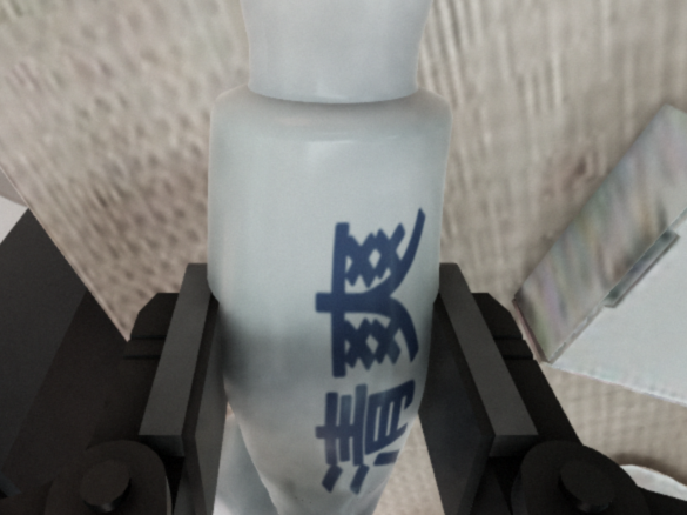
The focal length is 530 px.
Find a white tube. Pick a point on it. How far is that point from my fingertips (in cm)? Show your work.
Where the fingertips would meet: at (321, 325), depth ≈ 9.3 cm
White tube: at (318, 318), depth ≈ 7.3 cm
Ahead = object depth − fingertip depth = 7.3 − 9.3 = -2.0 cm
Right of the fingertips ≈ -0.2 cm
Down from the fingertips ≈ -0.4 cm
Total distance = √(ahead² + right² + down²) = √((-2.0)² + (-0.2)² + (-0.4)²) = 2.0 cm
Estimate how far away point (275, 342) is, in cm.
7.6
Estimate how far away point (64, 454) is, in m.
0.353
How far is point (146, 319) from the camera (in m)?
0.084
